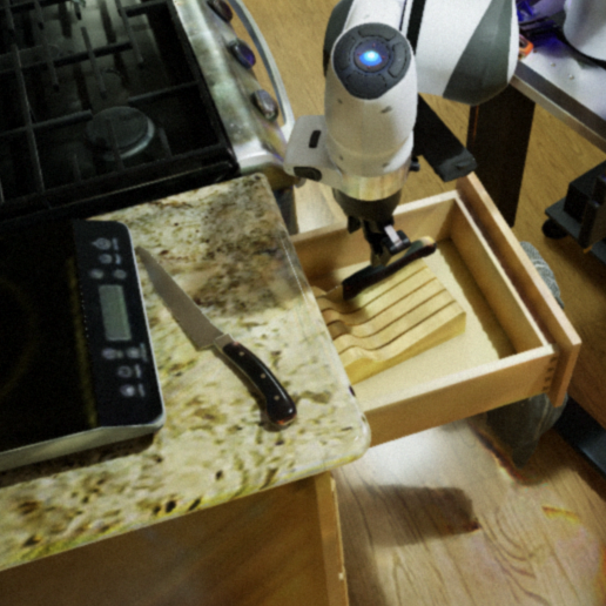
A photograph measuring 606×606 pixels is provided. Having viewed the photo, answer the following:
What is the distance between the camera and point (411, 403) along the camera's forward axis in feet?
3.361

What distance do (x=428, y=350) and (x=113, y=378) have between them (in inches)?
17.35

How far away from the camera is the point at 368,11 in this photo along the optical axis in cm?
81.3

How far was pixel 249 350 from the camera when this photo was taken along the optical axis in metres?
0.946

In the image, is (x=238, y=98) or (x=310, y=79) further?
(x=310, y=79)

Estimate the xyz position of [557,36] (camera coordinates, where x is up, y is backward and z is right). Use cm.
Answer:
(40.1, -132.2, 38.3)

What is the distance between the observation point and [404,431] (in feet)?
3.520

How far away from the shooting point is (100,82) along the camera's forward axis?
4.032ft

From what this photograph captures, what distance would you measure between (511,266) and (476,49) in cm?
36.8

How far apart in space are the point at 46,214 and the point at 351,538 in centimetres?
101.0

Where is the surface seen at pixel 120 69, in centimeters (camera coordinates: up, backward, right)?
(35.0, -133.0, -27.4)

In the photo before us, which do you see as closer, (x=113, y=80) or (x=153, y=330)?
(x=153, y=330)

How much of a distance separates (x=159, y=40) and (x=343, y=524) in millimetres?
1025

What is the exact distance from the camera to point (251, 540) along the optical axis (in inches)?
42.16

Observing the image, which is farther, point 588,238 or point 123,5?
point 123,5

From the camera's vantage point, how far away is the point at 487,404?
1.085 m

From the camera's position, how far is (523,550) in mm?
1761
